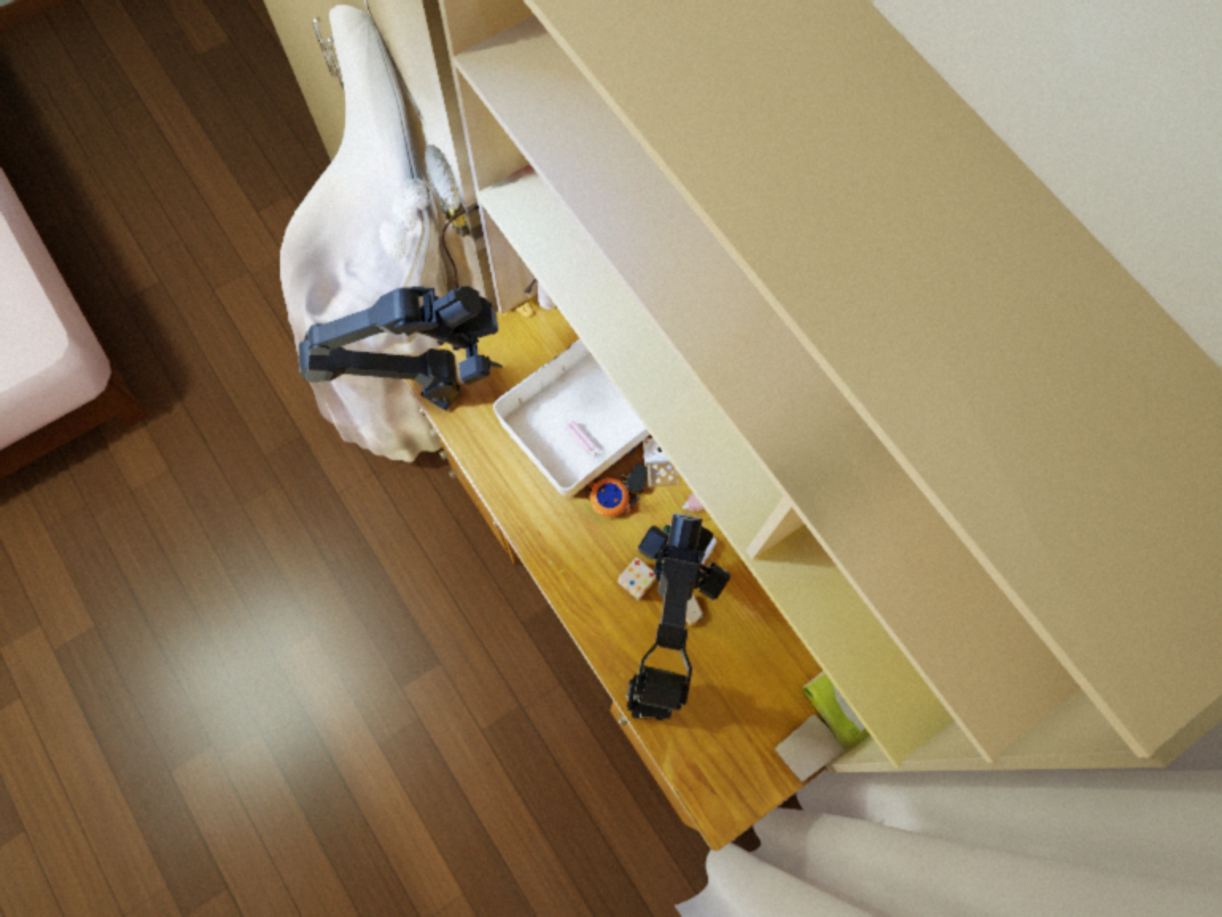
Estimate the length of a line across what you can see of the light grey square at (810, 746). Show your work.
Real size ≈ 10.9 cm
Endpoints: (788, 765), (830, 730)
Size in pixels = sqrt((830 - 788)^2 + (765 - 730)^2) = 55 px
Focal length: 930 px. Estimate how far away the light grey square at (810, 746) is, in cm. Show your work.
Distance = focal length * real size / size in pixels = 930 * 10.9 / 55 = 184.3 cm
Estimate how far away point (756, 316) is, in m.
1.236
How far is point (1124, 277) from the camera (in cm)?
90.9
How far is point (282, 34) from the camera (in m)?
2.499
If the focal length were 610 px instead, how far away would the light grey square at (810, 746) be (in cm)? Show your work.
Distance = focal length * real size / size in pixels = 610 * 10.9 / 55 = 120.9 cm
